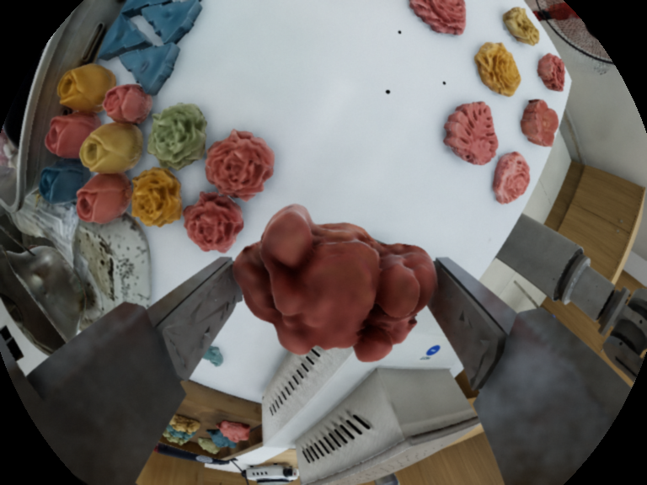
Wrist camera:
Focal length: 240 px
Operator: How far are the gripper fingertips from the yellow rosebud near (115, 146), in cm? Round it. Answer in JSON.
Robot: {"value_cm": 16}
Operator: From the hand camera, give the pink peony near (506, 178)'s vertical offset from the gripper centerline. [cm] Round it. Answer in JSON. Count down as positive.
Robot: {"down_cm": -4}
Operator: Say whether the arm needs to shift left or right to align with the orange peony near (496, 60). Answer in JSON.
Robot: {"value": "right"}
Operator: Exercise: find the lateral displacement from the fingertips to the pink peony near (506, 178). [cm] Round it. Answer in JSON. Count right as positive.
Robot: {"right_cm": 17}
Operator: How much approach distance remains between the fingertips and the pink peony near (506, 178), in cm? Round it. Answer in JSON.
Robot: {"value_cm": 14}
